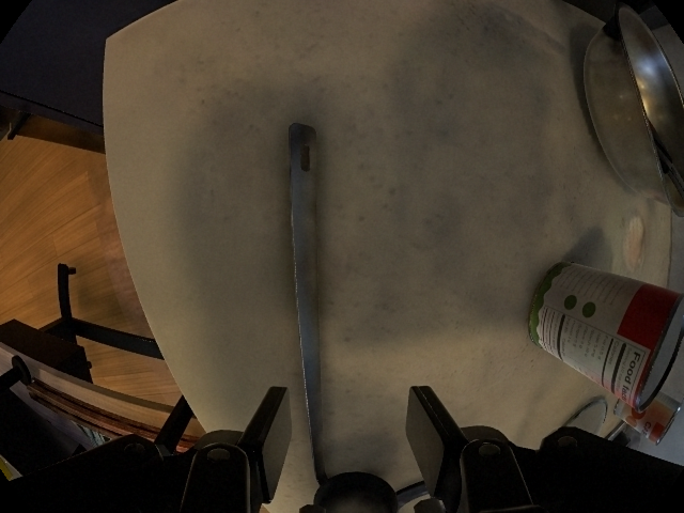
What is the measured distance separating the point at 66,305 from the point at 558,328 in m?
1.602

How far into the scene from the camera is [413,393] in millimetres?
82

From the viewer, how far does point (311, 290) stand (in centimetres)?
14.6

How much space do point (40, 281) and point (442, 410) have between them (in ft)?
6.429

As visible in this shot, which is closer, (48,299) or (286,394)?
(286,394)

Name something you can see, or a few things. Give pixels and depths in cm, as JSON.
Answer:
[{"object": "food can", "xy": [636, 315], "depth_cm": 8.7}, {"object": "metal serving utensil", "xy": [357, 499], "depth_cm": 17.2}]

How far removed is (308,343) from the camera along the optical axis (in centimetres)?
14.7

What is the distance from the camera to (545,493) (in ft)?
0.103

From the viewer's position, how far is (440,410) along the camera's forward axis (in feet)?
0.218

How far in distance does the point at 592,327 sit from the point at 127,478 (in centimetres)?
21.0

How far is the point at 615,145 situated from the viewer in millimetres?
129

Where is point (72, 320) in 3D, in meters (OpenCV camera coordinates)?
(-1.299, 0.306, 0.857)

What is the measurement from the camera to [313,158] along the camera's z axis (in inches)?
5.47

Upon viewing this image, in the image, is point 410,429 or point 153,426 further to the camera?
point 153,426

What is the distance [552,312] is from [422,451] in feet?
0.495

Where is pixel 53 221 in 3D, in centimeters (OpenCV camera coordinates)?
(-150.5, -18.1, 87.7)

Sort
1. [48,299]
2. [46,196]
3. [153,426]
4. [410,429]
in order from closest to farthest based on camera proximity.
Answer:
1. [410,429]
2. [153,426]
3. [46,196]
4. [48,299]

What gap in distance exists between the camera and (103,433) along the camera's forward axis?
0.277 meters
